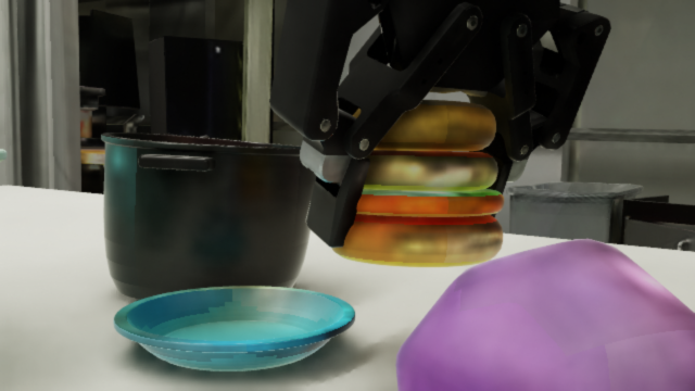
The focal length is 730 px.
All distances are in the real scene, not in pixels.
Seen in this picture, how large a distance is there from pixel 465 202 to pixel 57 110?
1551mm

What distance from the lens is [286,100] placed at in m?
0.252

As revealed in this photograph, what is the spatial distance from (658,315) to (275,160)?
24.5cm

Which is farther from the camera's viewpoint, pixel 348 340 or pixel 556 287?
pixel 348 340

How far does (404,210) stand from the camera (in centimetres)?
26.7

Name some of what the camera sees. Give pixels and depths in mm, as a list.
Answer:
- blue saucer (202,335): 305 mm
- toy food (414,174): 268 mm

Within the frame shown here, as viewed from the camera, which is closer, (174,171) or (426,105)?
(426,105)

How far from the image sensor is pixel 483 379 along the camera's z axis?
151mm

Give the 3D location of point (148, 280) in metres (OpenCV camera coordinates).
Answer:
(-0.099, 0.042, 0.365)

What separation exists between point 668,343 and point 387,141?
15.0 centimetres

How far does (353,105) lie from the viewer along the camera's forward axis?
0.917 ft

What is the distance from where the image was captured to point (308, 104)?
241mm

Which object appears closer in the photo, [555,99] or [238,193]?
[555,99]

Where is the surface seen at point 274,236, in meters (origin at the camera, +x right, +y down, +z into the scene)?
(-0.037, 0.021, 0.372)

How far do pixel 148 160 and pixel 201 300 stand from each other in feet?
0.227

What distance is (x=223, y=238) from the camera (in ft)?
1.177

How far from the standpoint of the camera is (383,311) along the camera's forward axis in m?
0.370

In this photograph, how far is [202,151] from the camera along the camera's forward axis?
35.1 centimetres
